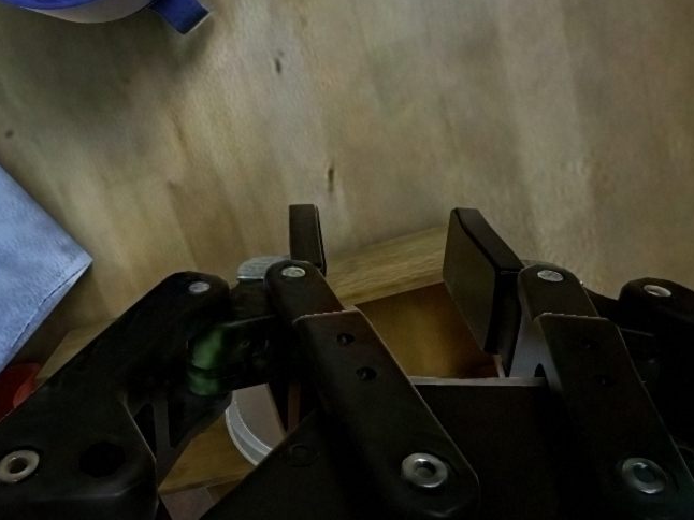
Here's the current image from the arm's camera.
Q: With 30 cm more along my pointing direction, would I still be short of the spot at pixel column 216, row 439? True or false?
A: False
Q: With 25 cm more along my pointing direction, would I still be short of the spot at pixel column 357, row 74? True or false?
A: False
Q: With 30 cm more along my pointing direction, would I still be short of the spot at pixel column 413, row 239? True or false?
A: False
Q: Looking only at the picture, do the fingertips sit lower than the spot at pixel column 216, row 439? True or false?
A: False.
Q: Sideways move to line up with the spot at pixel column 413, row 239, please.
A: Close to 5.0 cm to the right.
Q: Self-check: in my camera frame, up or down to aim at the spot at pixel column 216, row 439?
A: Nudge it down.
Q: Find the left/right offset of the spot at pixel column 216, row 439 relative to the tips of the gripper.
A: Probably 6.8 cm to the left.
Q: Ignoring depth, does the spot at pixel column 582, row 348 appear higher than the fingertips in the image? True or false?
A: False.
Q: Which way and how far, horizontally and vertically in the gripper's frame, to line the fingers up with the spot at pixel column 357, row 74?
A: It's 1.6 cm to the right and 1.4 cm up.
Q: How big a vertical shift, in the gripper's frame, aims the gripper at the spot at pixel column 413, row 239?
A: A correction of 7.7 cm down.
